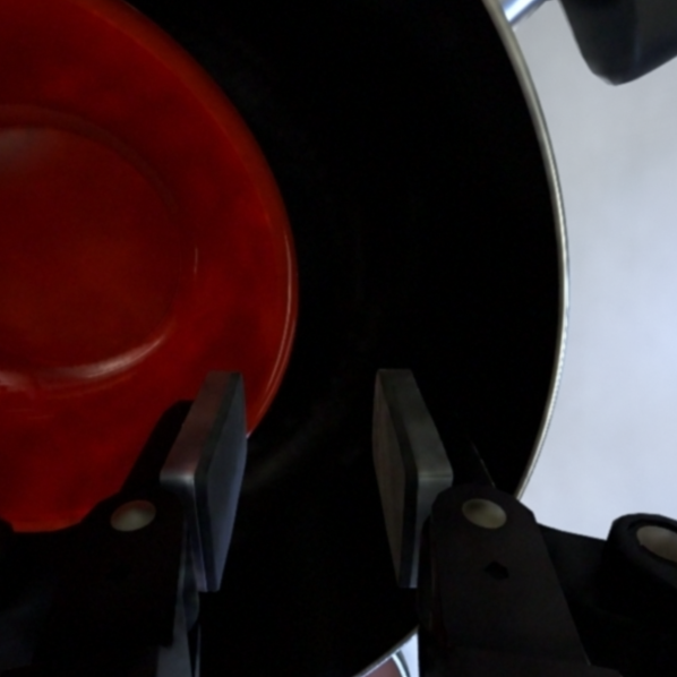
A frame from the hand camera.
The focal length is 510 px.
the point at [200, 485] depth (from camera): 6.8 cm
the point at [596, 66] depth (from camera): 11.1 cm
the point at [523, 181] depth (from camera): 10.9 cm
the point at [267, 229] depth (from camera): 14.3 cm
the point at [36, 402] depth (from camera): 19.0 cm
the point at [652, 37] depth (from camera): 9.8 cm
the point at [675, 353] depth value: 26.1 cm
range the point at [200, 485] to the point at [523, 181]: 8.8 cm
